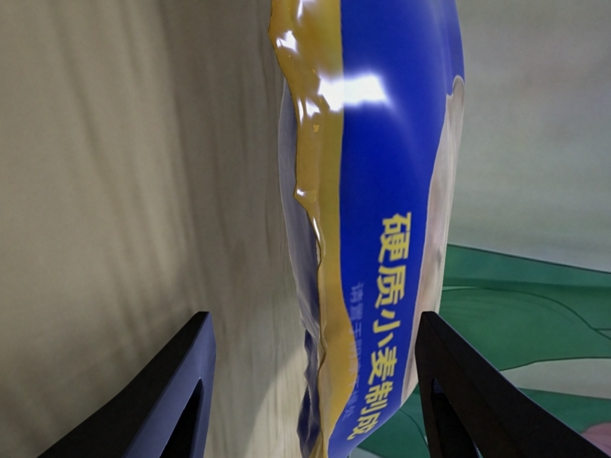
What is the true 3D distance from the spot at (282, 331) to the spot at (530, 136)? 32.4 cm.
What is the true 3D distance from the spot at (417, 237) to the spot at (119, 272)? 7.4 cm.
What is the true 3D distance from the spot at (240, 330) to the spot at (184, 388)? 5.7 cm.
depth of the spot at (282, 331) 19.0 cm.
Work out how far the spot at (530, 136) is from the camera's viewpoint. 40.5 cm.
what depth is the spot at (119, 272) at 8.0 cm.
